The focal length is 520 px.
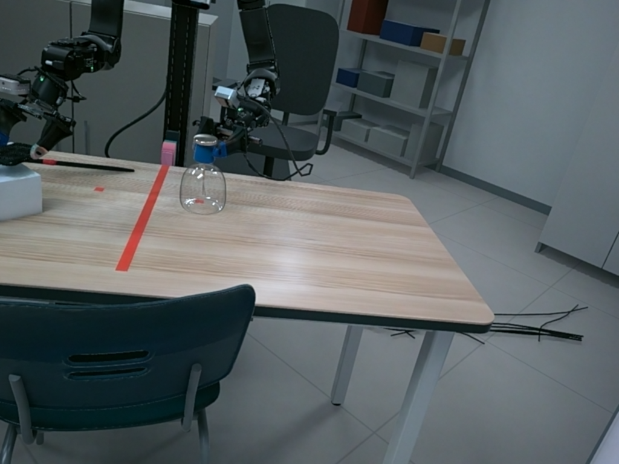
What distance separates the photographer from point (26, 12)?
5.584ft

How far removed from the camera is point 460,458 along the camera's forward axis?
5.182 feet

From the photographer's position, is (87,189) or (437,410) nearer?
(87,189)

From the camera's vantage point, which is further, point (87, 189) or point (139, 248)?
point (87, 189)

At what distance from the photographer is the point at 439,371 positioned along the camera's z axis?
1023mm

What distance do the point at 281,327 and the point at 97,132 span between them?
996 mm

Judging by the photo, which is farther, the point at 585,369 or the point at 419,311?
the point at 585,369

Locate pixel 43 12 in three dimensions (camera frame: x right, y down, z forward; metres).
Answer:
(-0.869, -0.717, 1.707)

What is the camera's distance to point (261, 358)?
1.836 meters

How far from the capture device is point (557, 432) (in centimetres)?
175.6

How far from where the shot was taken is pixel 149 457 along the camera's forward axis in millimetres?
1398

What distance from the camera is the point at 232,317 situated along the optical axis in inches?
32.83

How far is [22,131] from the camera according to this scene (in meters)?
1.868

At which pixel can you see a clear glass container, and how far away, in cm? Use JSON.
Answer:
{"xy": [204, 178], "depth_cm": 104.0}

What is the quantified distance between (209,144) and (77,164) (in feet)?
1.262

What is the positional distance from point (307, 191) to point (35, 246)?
668mm

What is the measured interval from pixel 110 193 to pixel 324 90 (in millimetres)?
1952

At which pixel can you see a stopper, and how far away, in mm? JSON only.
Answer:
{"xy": [208, 141], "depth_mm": 1021}

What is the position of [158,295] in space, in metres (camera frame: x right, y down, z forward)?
(-0.241, 0.101, 0.831)

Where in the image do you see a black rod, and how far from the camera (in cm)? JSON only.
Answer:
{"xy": [77, 164], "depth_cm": 120.2}
